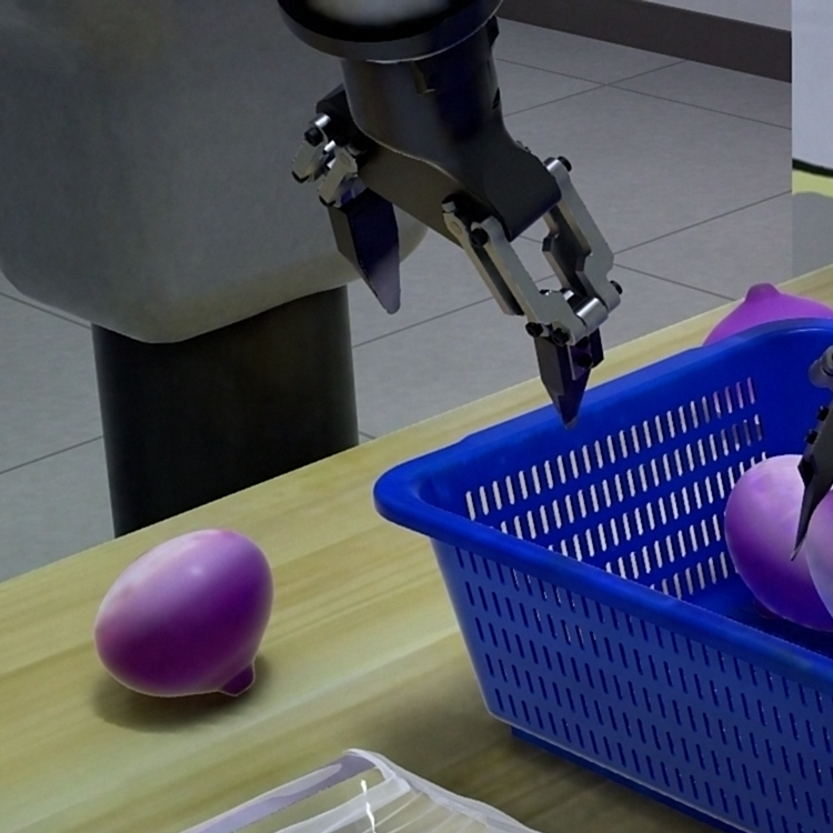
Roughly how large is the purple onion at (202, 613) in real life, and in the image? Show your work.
True size ≈ 6.9 cm
Edge pixels: (98, 613), (271, 613)
Size in pixels = 271 − 98 = 173 px
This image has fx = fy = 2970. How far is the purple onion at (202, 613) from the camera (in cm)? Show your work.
Depth = focal length × true size / size in pixels = 2970 × 6.9 / 173 = 118.5 cm
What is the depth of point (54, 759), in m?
1.169
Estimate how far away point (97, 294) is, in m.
1.390
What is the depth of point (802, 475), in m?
1.070
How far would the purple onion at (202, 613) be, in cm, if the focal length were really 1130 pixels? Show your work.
Depth = focal length × true size / size in pixels = 1130 × 6.9 / 173 = 45.1 cm
